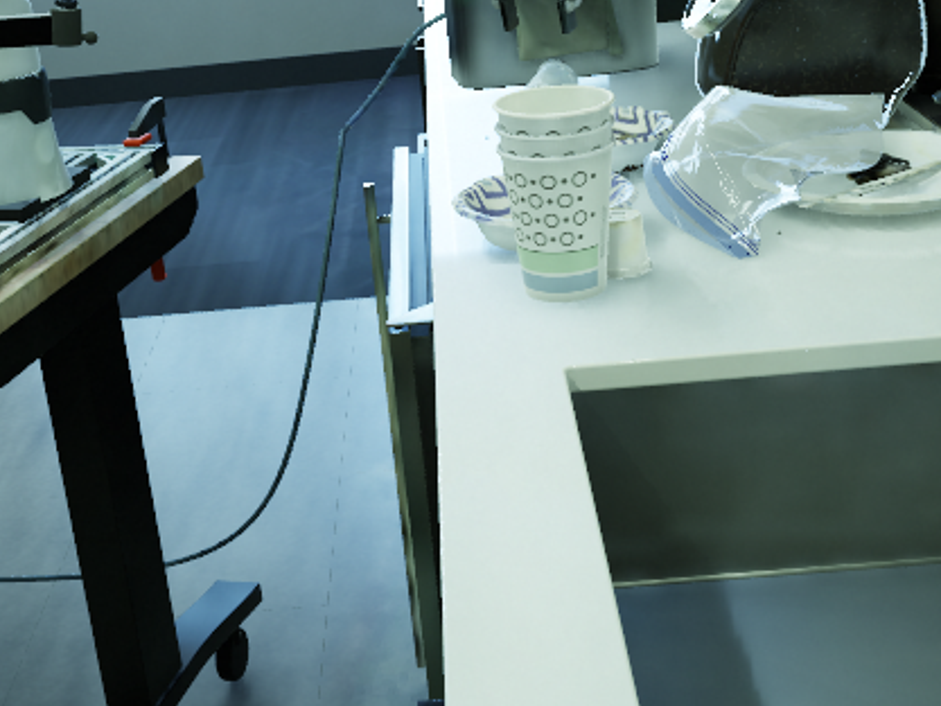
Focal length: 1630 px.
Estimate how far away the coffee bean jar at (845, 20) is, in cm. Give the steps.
Physical span ≈ 17.8 cm
Edges: (738, 3), (927, 34)
Apparent span = √((927 − 738)² + (34 − 3)²) = 192 px
Depth = focal length × physical span / apparent span = 1630 × 17.8 / 192 = 151.1 cm
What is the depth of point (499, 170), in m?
1.570
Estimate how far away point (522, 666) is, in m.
0.757
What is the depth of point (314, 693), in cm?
227.8
